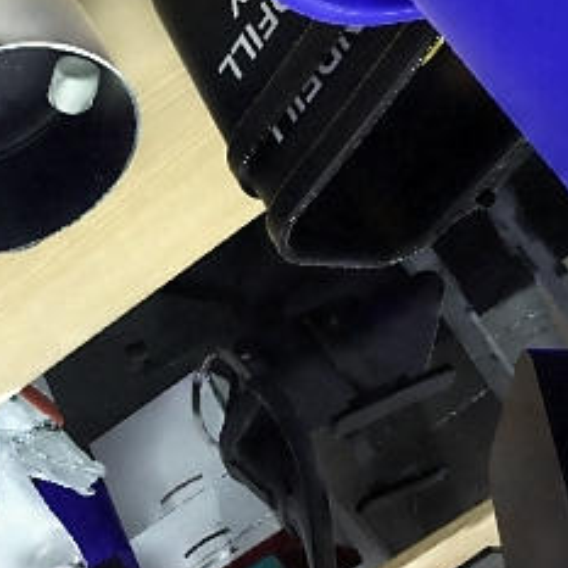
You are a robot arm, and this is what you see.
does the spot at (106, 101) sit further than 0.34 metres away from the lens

Yes

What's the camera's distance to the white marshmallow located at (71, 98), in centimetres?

Around 61.6 centimetres

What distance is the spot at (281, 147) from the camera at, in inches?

Around 19.7 inches

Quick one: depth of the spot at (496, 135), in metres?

Around 0.546 metres

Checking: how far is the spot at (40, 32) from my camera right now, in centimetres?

Around 50.9 centimetres

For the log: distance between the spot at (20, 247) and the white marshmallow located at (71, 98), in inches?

Around 3.9 inches

